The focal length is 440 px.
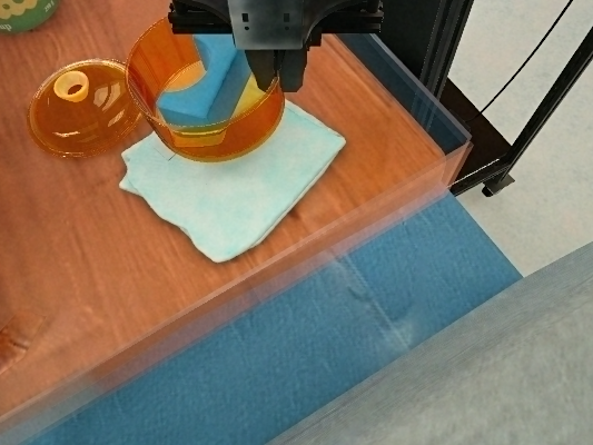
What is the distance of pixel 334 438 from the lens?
201 mm

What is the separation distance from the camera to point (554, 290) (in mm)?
227

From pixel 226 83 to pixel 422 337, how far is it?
1.026 feet

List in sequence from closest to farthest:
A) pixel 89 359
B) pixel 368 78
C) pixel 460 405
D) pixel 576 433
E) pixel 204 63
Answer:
pixel 576 433
pixel 460 405
pixel 89 359
pixel 204 63
pixel 368 78

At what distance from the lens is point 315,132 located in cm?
28.9

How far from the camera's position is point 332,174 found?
0.285 metres

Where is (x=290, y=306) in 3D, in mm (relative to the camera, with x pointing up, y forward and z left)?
(-86, 456, 6)

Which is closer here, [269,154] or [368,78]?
[269,154]

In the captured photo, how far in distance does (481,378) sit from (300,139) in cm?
17.6

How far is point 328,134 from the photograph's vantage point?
288 millimetres

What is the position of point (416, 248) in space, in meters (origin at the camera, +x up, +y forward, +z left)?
(-0.028, 0.473, -0.128)

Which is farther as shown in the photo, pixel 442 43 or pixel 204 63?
pixel 442 43

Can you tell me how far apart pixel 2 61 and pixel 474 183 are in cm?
77.8

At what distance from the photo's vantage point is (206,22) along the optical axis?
210mm

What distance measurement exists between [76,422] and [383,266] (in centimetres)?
33.9

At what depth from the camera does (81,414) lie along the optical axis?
425mm

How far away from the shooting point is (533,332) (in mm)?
186
